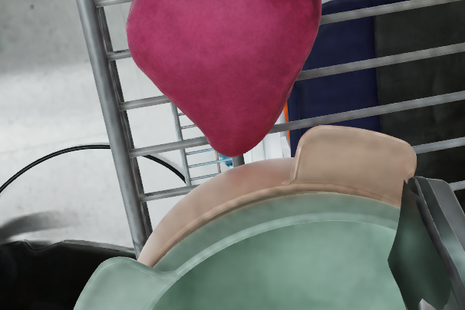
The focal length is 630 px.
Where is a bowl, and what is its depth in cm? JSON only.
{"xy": [317, 157], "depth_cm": 19.4}
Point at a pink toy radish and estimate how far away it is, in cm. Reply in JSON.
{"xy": [219, 35], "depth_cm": 18.6}
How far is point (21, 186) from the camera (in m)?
1.04
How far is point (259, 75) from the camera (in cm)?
19.2
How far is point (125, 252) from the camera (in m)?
1.08
